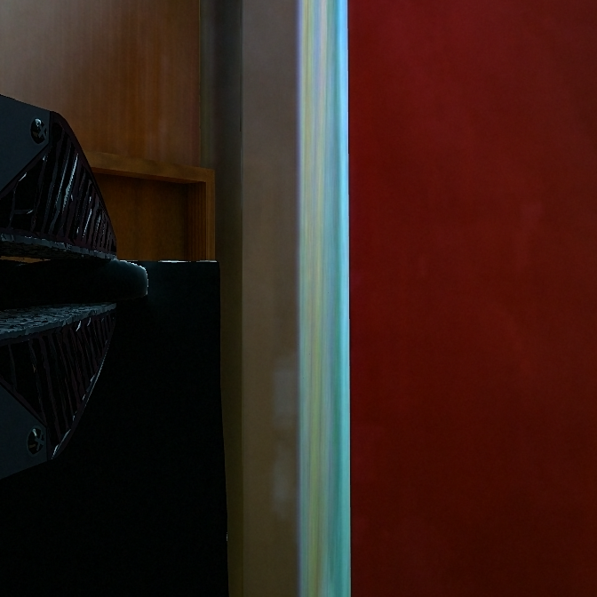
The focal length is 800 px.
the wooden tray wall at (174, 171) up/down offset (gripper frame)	up by 58 millimeters
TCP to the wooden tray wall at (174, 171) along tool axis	235 millimeters
